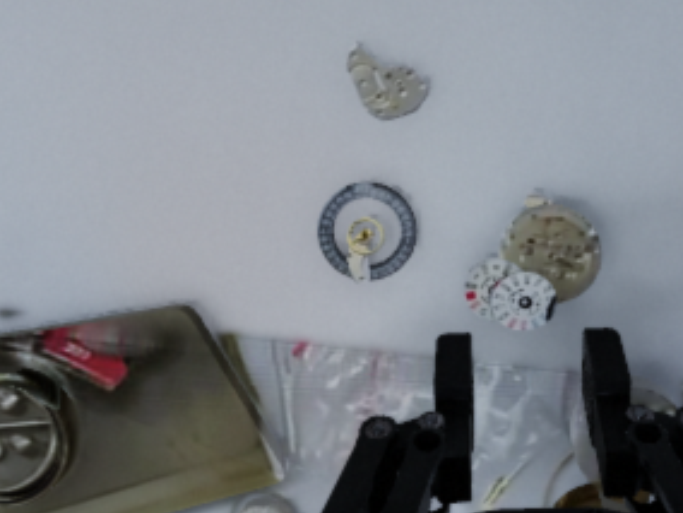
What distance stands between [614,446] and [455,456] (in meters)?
0.030

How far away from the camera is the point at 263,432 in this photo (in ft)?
0.731

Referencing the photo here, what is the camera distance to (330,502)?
0.148 metres

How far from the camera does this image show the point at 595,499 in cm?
20.5

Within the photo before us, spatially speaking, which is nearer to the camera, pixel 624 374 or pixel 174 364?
pixel 624 374

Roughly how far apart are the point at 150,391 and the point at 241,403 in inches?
0.94

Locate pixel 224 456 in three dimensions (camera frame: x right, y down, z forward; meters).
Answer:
(-0.028, 0.051, 0.225)

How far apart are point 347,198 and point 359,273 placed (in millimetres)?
19

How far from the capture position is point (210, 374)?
0.724ft

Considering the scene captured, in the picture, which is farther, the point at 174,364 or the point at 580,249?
the point at 174,364

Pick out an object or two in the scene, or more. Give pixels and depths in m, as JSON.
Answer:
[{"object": "white day disc", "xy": [523, 302], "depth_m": 0.201}, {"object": "olive tray", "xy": [126, 434], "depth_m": 0.228}, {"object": "dark grey date ring", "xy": [407, 239], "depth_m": 0.207}]

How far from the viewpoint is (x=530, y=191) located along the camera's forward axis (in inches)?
7.81

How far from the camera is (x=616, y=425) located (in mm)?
155

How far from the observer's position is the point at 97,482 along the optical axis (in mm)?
232

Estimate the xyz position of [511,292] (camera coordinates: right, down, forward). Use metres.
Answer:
(0.044, 0.009, 0.201)

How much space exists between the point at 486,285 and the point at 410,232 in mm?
24

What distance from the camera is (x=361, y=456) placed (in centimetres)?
15.6
